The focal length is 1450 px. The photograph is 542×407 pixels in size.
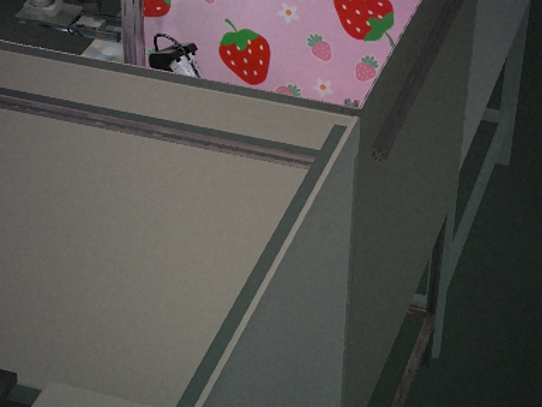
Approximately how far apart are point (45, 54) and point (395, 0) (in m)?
1.390

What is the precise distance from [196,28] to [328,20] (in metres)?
0.429

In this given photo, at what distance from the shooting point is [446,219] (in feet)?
14.829

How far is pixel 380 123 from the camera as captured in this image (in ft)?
10.170

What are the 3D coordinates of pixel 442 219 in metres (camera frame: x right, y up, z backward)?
(0.510, -0.048, -4.317)

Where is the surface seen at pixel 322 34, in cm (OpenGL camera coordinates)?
(15.2, 49.9, -429.2)

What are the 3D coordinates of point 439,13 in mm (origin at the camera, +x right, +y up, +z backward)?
(408, 459, -3506)

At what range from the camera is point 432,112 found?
3.707m

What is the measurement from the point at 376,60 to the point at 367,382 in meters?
1.083

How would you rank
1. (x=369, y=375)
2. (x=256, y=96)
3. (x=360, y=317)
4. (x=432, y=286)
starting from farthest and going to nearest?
(x=432, y=286), (x=369, y=375), (x=360, y=317), (x=256, y=96)

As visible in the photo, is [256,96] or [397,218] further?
[397,218]

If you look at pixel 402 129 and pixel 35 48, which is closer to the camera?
pixel 35 48

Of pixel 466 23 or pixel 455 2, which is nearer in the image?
pixel 455 2

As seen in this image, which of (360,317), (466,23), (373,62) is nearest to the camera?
(360,317)

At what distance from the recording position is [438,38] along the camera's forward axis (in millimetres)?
3352

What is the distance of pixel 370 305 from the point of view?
3.429 metres

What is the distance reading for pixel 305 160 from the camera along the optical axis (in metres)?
2.951

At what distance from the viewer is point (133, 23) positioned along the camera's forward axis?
175.39 inches

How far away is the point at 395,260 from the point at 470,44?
0.821m

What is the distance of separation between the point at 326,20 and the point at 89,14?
3.824 ft

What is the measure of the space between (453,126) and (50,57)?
4.777ft

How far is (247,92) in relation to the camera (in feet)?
9.702

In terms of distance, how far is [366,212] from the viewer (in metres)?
3.148
